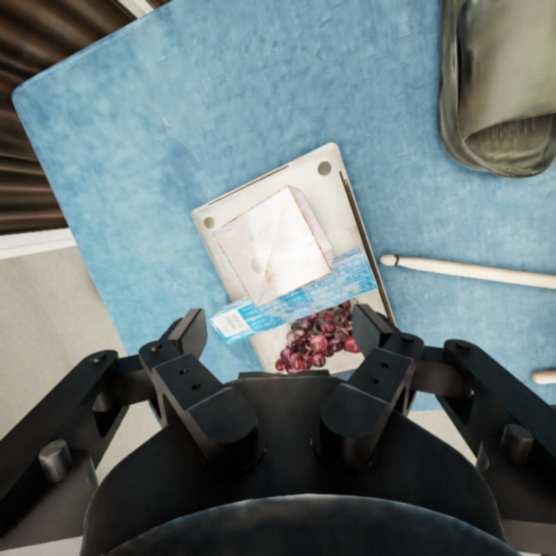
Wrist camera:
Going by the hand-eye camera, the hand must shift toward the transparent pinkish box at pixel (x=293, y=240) up.
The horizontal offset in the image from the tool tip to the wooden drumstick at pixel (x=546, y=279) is 30.4 cm right.
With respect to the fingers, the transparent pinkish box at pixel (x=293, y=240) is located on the right.
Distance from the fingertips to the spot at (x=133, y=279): 34.7 cm.
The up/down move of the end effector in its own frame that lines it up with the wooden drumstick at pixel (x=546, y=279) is 1.6 cm down.
